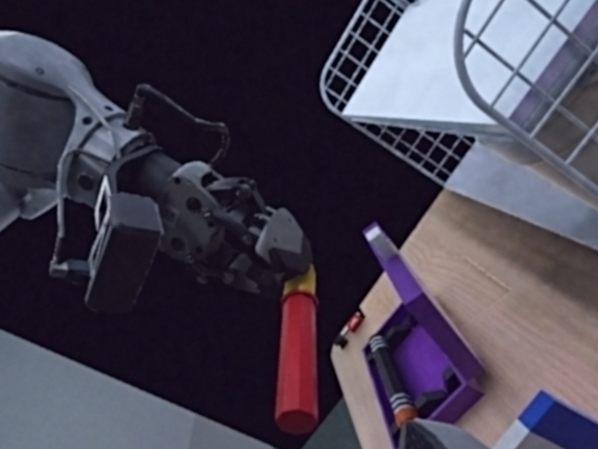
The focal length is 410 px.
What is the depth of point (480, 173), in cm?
53.4
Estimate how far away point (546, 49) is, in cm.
19.8
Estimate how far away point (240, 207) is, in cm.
30.9
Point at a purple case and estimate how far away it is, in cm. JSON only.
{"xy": [421, 337], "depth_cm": 49.9}
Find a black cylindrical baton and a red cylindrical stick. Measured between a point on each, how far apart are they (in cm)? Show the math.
Black cylindrical baton: at (378, 342), depth ~ 52.7 cm
Red cylindrical stick: at (303, 352), depth ~ 25.2 cm
Offset in the image plane ~ 12.2 cm
Depth offset = 52.7 - 25.2 = 27.5 cm
Distance = sqrt(offset in the image plane**2 + depth offset**2) = sqrt(12.2**2 + 27.5**2) = 30.1 cm
